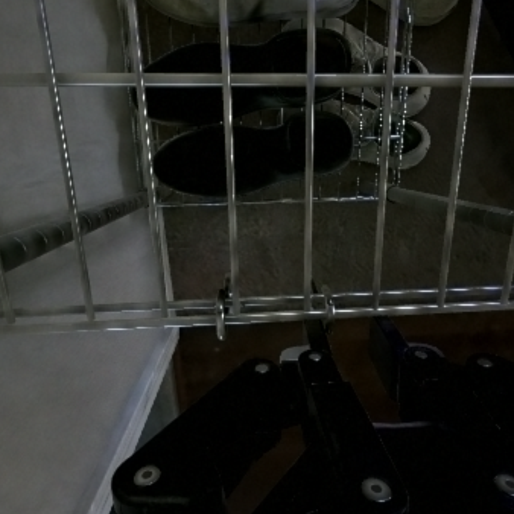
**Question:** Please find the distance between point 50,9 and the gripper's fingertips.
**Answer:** 42.7cm.

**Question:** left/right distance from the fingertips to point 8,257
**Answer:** 18.8cm to the left.

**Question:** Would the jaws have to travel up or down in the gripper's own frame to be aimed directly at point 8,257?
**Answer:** Up.

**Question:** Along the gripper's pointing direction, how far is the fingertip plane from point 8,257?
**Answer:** 5.6cm.

